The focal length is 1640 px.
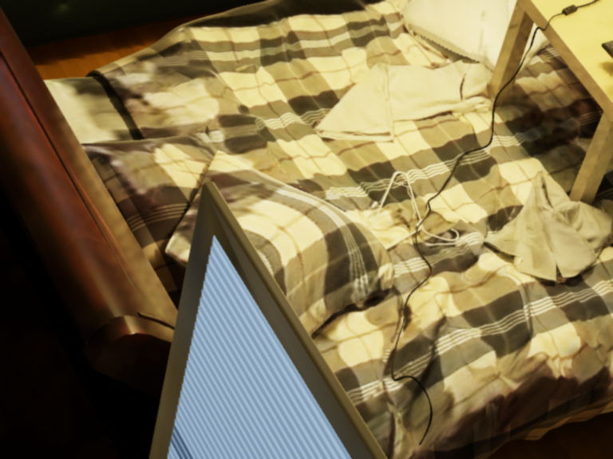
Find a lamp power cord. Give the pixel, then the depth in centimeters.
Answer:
[565,12], 478.2 centimeters

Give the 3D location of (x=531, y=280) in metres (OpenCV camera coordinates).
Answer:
(0.627, 0.143, 4.568)

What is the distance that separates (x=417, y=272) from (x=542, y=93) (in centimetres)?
95.2

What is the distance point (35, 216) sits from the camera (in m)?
3.528

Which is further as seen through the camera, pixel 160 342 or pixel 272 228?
pixel 272 228

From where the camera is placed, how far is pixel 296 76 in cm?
502.9

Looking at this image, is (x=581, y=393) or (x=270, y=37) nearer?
(x=581, y=393)

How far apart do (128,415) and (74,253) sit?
1102 mm

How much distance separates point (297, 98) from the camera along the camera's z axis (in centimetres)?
496.6

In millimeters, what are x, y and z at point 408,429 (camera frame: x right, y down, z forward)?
(266, 525, 4293)

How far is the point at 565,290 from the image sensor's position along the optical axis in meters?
4.581

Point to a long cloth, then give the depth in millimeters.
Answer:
[371,99], 4986 millimeters

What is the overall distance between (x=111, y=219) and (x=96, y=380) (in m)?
1.022

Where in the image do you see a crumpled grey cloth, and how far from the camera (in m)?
[545,241], 4.651 m

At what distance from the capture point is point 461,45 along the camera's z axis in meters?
5.168

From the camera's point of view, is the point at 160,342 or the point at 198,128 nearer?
the point at 160,342

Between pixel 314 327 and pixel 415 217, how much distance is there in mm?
584

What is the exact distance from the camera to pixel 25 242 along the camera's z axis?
492.6cm

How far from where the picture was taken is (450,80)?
16.821ft

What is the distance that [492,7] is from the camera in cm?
524.5
